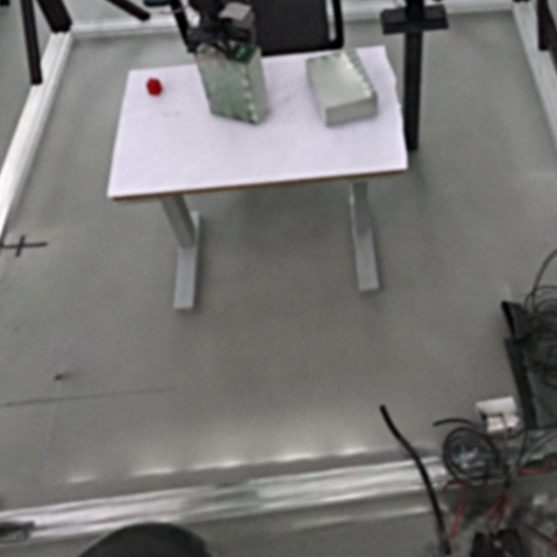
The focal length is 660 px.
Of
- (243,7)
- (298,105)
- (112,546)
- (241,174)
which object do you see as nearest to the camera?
(112,546)

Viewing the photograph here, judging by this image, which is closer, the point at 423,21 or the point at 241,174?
the point at 241,174

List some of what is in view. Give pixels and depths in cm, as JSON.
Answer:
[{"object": "grey-green box", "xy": [234, 96], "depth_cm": 179.1}]

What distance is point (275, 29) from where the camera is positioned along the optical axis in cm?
231.0

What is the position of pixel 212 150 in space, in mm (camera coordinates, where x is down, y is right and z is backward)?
(-353, -181, -1826)

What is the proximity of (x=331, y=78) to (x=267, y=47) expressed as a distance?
554 mm

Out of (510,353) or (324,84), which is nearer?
(324,84)

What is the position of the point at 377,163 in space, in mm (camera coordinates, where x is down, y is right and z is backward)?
(-304, 261, -1721)

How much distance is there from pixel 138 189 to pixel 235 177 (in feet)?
0.835

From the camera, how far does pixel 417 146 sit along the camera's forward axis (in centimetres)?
247.9

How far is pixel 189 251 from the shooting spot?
2.336m

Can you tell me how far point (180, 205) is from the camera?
2.181 meters

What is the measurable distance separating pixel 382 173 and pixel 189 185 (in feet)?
1.676

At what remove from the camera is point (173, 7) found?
2.227 meters

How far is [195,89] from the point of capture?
6.463ft

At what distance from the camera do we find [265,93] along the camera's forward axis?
1827mm

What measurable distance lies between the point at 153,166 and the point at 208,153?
0.150 metres

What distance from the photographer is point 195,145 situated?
184.4 cm
